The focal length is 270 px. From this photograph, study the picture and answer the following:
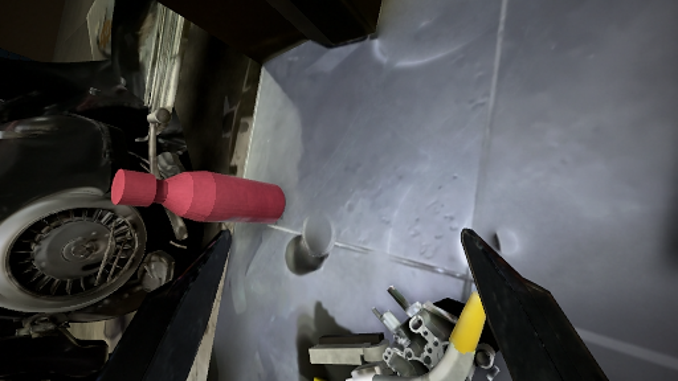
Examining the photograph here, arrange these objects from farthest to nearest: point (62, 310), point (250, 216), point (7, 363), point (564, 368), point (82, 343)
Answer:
1. point (82, 343)
2. point (7, 363)
3. point (62, 310)
4. point (250, 216)
5. point (564, 368)

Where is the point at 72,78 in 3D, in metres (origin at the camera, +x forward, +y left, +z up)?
(0.529, 0.531, 0.223)

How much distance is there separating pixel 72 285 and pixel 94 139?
0.902 ft

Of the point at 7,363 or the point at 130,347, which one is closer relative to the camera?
the point at 130,347

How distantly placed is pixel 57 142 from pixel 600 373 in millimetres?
681

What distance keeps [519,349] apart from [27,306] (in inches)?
27.32

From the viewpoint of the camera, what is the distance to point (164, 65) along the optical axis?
0.57 meters

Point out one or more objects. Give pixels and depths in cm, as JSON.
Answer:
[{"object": "red bottle", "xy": [213, 196], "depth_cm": 33.4}]

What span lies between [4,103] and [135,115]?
18.7 cm

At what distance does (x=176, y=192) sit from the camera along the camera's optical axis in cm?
31.2

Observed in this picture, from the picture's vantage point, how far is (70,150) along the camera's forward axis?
467 millimetres

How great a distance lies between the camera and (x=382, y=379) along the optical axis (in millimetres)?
262

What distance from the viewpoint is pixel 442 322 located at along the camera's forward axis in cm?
26.4

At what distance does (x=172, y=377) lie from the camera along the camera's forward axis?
7.5 centimetres

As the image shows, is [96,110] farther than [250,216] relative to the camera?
Yes

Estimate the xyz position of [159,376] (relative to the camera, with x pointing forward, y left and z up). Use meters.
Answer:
(0.070, 0.047, -0.049)

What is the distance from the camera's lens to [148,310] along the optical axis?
0.08 metres

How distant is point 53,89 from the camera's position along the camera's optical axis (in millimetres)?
508
